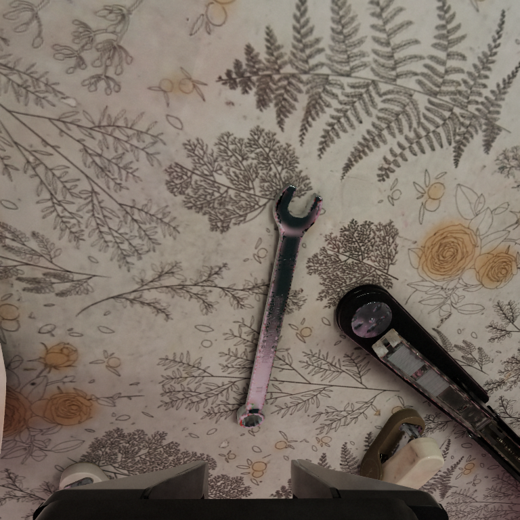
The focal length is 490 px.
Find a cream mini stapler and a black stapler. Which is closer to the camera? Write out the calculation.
Cream mini stapler: pixel (399, 456), depth ≈ 34.0 cm
Black stapler: pixel (385, 323), depth ≈ 30.5 cm
Compare the depths: 30.5 < 34.0
Closer to the camera: black stapler
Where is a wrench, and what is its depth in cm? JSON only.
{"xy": [291, 228], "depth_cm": 26.5}
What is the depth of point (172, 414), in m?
0.316
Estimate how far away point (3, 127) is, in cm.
22.1
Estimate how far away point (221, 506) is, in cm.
8.8
